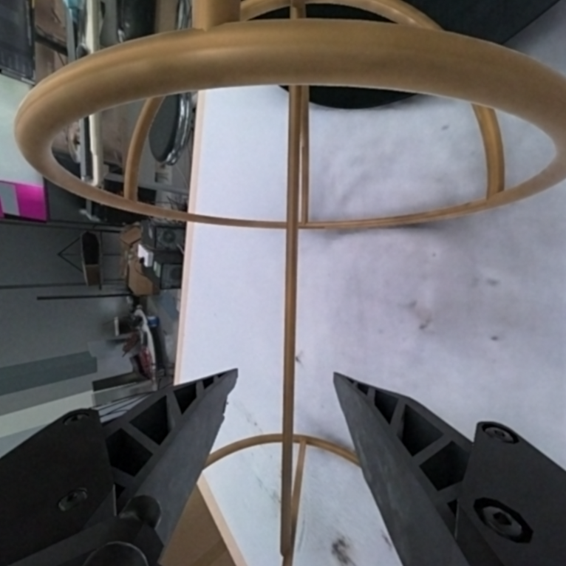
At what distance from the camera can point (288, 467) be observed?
0.116 m

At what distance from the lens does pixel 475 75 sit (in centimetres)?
2.7

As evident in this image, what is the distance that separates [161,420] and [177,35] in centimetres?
8.8

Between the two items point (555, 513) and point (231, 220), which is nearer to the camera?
point (555, 513)

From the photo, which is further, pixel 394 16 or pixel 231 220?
pixel 231 220

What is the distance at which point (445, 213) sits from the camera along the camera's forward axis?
119mm

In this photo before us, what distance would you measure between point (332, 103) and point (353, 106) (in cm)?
1.9

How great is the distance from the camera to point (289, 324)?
10.8 centimetres

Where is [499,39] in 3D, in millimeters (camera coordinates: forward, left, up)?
(99, -89, 100)

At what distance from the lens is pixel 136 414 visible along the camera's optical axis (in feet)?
0.213

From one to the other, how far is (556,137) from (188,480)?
0.352 ft

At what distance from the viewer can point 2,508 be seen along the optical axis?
34mm

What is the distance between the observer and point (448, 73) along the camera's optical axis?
0.027 meters

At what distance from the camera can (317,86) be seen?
0.599 feet

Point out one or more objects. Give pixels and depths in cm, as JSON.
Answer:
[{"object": "gold wire hat stand", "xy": [507, 72], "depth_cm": 2.8}]

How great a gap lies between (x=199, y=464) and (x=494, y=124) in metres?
0.154

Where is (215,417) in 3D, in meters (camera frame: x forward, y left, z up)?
(0.084, 0.024, -0.047)

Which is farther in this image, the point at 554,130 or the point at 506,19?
the point at 506,19
